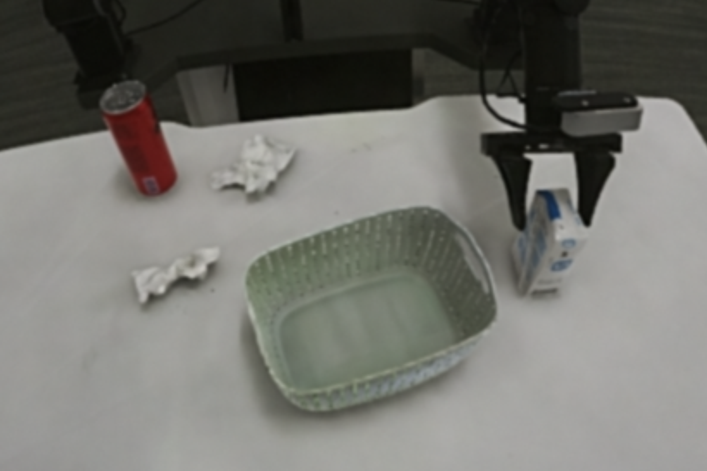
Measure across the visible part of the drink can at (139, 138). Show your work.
Real size ≈ 5.6 cm
Edges: (117, 149), (161, 129)
Size in pixels = √((161 - 117)² + (149 - 129)²) = 48 px
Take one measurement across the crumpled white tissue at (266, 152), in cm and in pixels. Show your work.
Real size ≈ 6.0 cm
Edges: (243, 146), (289, 159)
Size in pixels = √((289 - 243)² + (159 - 146)²) = 48 px
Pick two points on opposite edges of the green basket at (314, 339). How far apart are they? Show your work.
Real size ≈ 16.4 cm
Edges: (345, 222), (401, 390)
Size in pixels = √((401 - 345)² + (390 - 222)²) = 177 px
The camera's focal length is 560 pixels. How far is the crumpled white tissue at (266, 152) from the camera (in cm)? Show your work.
Depth = focal length × real size / size in pixels = 560 × 6.0 / 48 = 70.0 cm
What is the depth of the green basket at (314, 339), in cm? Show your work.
Depth = focal length × real size / size in pixels = 560 × 16.4 / 177 = 51.9 cm
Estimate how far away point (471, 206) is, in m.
0.627
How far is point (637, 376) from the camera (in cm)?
49.8
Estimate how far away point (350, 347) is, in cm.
54.8
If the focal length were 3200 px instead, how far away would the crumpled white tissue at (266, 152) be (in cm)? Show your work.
Depth = focal length × real size / size in pixels = 3200 × 6.0 / 48 = 400.0 cm
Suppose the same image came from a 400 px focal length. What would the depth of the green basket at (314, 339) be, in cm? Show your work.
Depth = focal length × real size / size in pixels = 400 × 16.4 / 177 = 37.1 cm
